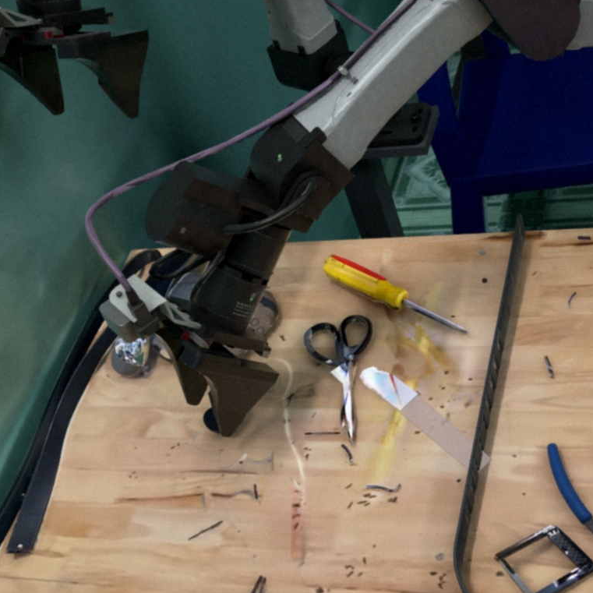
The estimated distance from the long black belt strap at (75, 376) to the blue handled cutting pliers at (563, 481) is 535 millimetres.
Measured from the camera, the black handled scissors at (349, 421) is 1070 millimetres away.
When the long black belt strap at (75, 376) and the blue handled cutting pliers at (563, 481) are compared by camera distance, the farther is the long black belt strap.
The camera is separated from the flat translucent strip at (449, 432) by 1030 millimetres.
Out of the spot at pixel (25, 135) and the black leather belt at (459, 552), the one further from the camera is the spot at pixel (25, 135).
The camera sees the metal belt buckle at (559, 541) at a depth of 904 millimetres.
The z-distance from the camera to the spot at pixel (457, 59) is 2452 millimetres.
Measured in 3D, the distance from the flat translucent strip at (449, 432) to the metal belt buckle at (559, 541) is 162 millimetres.
